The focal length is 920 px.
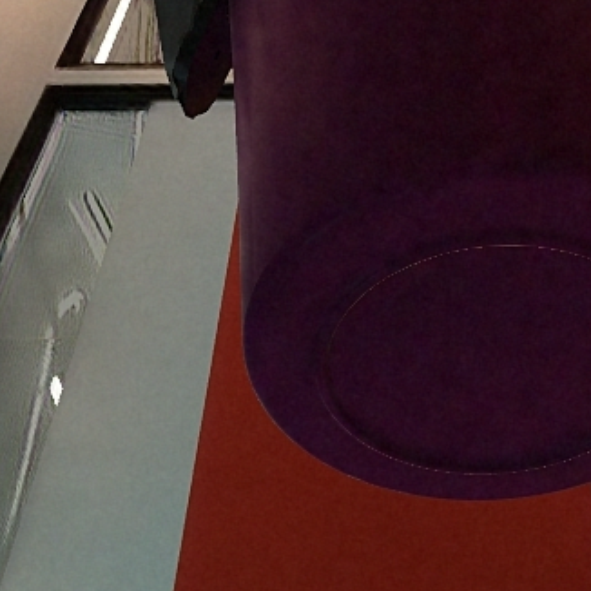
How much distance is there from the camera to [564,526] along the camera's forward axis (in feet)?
2.15

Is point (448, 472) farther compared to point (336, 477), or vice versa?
point (336, 477)

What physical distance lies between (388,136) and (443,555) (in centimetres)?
60.5

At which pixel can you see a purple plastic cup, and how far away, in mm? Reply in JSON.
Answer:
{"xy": [501, 127], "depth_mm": 81}

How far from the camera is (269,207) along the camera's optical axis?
0.10 meters

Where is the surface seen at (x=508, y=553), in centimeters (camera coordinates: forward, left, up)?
(64.6, -15.0, -18.1)

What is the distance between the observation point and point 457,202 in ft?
0.27

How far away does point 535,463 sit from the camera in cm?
10.8

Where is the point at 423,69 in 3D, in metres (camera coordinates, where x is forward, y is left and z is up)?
(0.089, -0.013, 0.022)

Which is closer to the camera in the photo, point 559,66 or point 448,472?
point 559,66

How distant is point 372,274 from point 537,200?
0.056 feet

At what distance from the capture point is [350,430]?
10.5 cm

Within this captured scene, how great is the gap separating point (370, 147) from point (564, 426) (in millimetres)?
42

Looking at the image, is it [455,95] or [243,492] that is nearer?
[455,95]

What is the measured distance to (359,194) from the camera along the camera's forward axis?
8.3cm

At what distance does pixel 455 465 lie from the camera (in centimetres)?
10.9

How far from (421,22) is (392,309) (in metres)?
0.03

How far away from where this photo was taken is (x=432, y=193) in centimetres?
8.1
